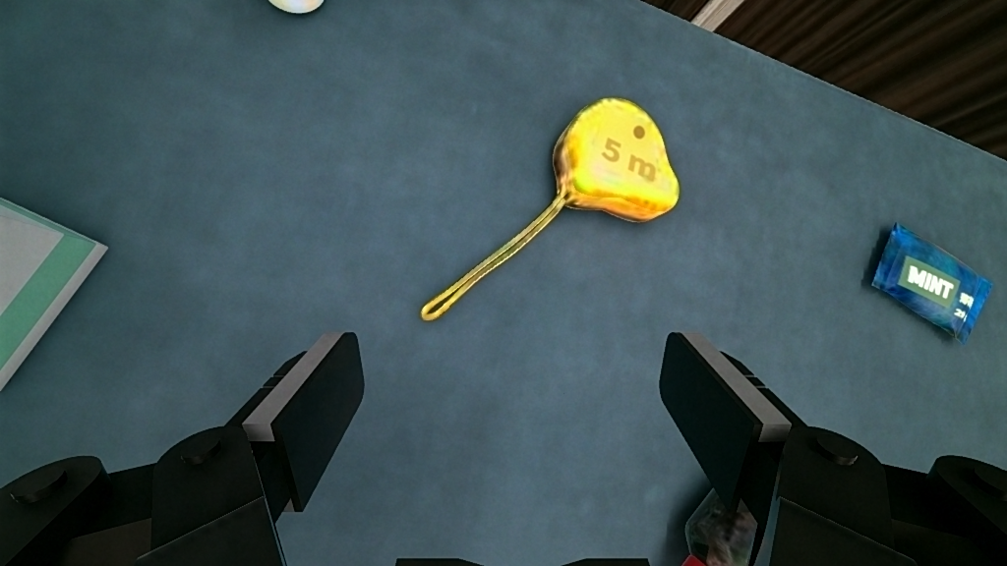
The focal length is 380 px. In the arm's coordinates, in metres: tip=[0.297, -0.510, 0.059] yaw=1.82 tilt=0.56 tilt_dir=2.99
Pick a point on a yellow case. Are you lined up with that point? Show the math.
Yellow case: at (608, 156)
Spot straight below the gripper: (459, 342)
Offset right in the picture: about 0.088 m
Offset up in the picture: about 0.114 m
Picture right, in the arm's axes = (cos(yaw), sin(yaw)) = (cos(1.82), sin(1.82)) = (-0.247, 0.969)
Picture up, in the arm's axes = (-sin(yaw), cos(yaw)) = (-0.969, -0.247)
Move = offset right * picture right + offset up * picture up = 0.088 * (-0.247, 0.969) + 0.114 * (-0.969, -0.247) = (-0.132, 0.057) m
Goal = tip + move = (0.297, -0.510) + (-0.132, 0.057) = (0.165, -0.453) m
Distance to move = sqrt((-0.132)^2 + 0.057^2) = 0.144 m
Lined up (within 0.02 m)? 0.144 >= 0.02, so no
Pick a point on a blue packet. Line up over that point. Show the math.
Blue packet: at (957, 309)
Spot straight below the gripper: (459, 342)
Offset right in the picture: about 0.402 m
Offset up in the picture: about 0.026 m
Picture right, in the arm's axes = (cos(yaw), sin(yaw)) = (cos(1.82), sin(1.82)) = (-0.247, 0.969)
Picture up, in the arm's axes = (-sin(yaw), cos(yaw)) = (-0.969, -0.247)
Move = offset right * picture right + offset up * picture up = 0.402 * (-0.247, 0.969) + 0.026 * (-0.969, -0.247) = (-0.124, 0.383) m
Goal = tip + move = (0.297, -0.510) + (-0.124, 0.383) = (0.173, -0.127) m
Distance to move = sqrt((-0.124)^2 + 0.383^2) = 0.403 m
Lined up before moving (within 0.02 m)? 0.403 >= 0.02, so no
